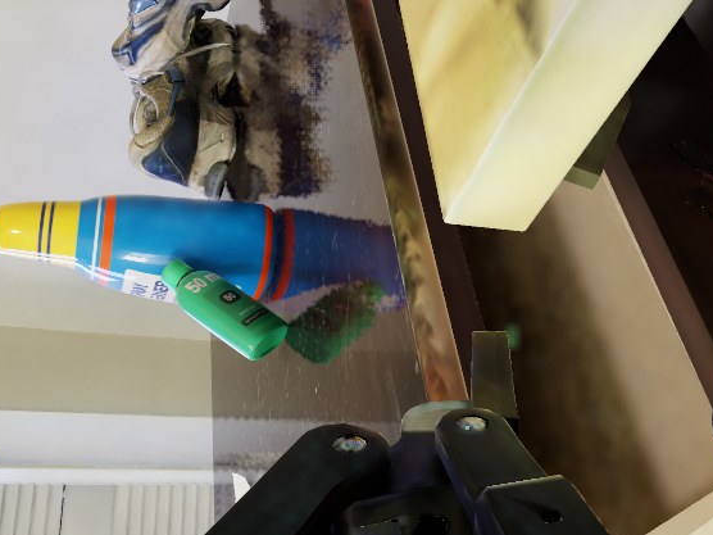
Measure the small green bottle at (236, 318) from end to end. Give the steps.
Actual span: about 8.3 cm
Edge pixels: (180, 278), (276, 347)
Apparent span = sqrt((276 - 180)^2 + (347 - 278)^2) = 118 px
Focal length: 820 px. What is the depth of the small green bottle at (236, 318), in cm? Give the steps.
Distance from the camera = focal length * actual span / apparent span = 820 * 8.3 / 118 = 57.7 cm
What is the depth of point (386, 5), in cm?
55.7
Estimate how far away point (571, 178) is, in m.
0.265
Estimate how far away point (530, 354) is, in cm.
49.5
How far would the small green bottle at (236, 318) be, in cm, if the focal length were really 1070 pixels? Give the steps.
Distance from the camera = focal length * actual span / apparent span = 1070 * 8.3 / 118 = 75.3 cm
